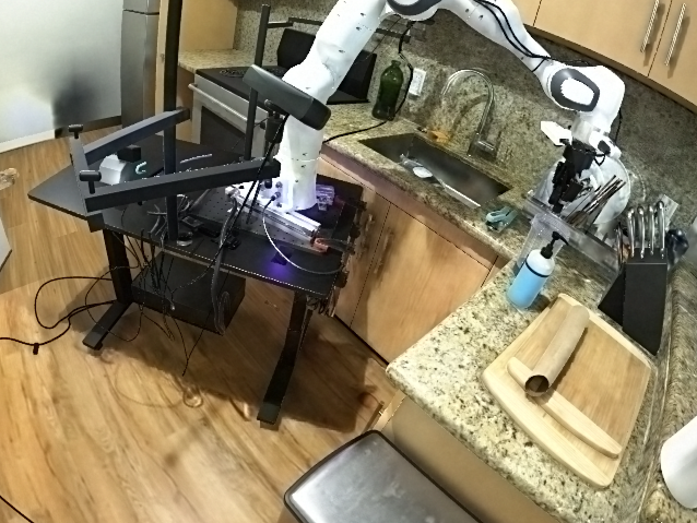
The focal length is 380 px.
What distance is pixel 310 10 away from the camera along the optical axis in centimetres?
191.5

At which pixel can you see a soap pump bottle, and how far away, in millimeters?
[530,277], 747 millimeters

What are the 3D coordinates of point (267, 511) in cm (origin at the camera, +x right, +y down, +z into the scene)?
(-25.9, 83.4, 105.7)

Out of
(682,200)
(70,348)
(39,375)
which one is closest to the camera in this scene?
(682,200)

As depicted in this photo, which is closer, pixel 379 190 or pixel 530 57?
pixel 530 57

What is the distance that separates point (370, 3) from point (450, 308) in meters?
0.94

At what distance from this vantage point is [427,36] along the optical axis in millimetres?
1512

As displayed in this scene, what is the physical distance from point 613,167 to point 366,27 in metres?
0.97

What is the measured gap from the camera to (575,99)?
2.115 ft

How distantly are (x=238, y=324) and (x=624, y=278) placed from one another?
58.72 inches

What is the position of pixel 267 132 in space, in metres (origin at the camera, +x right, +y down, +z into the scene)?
(-0.101, -0.160, 0.447)

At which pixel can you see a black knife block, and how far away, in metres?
(648,278), 0.722 metres

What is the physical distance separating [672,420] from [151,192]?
34.23 inches

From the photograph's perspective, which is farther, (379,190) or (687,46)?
(379,190)

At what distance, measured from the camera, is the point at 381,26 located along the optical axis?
1.65 metres

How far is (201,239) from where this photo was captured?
0.91 meters

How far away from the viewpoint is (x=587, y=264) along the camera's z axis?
103.2 centimetres

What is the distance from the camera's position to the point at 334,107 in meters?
1.66

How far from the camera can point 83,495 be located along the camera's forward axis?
88.6 cm
